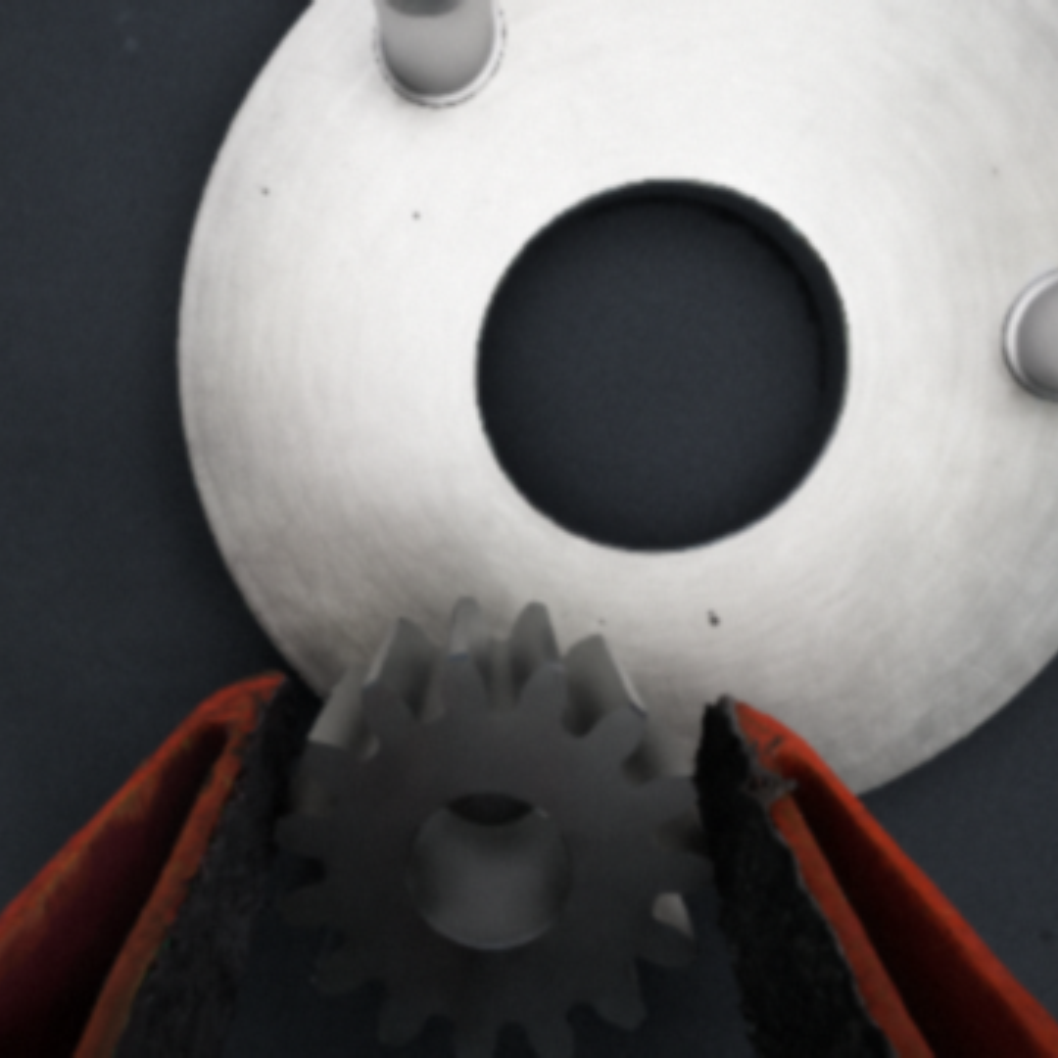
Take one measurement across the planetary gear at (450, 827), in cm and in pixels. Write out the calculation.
Physical span ≈ 4.2 cm
Edge pixels: (271, 827), (699, 827)
Span in the image = 699 − 271 = 428 px
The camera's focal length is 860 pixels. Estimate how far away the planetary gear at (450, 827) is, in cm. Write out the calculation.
Distance from the camera = focal length × physical span / span in the image = 860 × 4.2 / 428 = 8.4 cm
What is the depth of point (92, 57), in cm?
12.7
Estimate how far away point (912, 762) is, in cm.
12.5
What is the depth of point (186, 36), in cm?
12.6
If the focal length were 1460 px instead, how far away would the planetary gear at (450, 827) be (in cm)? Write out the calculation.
Distance from the camera = focal length × physical span / span in the image = 1460 × 4.2 / 428 = 14.3 cm
